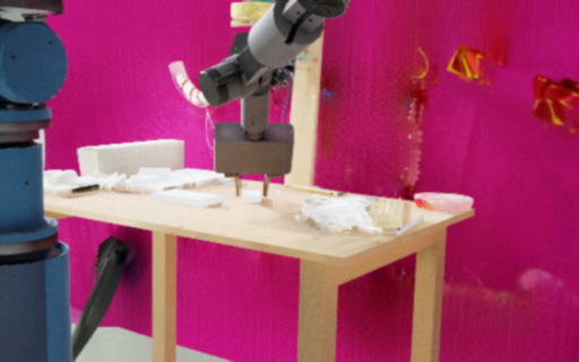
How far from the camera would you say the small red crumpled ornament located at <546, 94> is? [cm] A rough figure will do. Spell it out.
One hundred forty-one centimetres.
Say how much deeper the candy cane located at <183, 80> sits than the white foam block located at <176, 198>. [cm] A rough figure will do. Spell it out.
Fifty centimetres.
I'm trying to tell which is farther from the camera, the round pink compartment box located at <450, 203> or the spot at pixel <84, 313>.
The spot at pixel <84, 313>.
